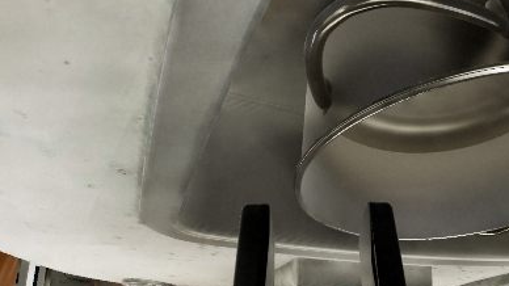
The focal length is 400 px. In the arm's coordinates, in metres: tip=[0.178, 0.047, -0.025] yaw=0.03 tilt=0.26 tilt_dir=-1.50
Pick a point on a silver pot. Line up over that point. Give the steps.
Silver pot: at (412, 127)
Going straight down, the gripper lands at: (314, 93)
Offset right in the image ≈ 0.055 m
Offset up in the image ≈ -0.072 m
Image right, in the arm's axes = (cos(yaw), sin(yaw)) = (cos(0.03), sin(0.03)) = (1.000, 0.030)
Image up, in the arm's axes = (-sin(yaw), cos(yaw)) = (-0.030, 1.000)
Move = offset right · image right + offset up · image up = 0.055 · (1.000, 0.030) + (-0.072) · (-0.030, 1.000) = (0.057, -0.070) m
New position = tip + move = (0.178, 0.047) + (0.057, -0.070) = (0.235, -0.023) m
Length of the move = √(0.057² + (-0.070)²) = 0.090 m
Lined up to begin with (within 0.02 m)? 0.090 ≥ 0.02, so no
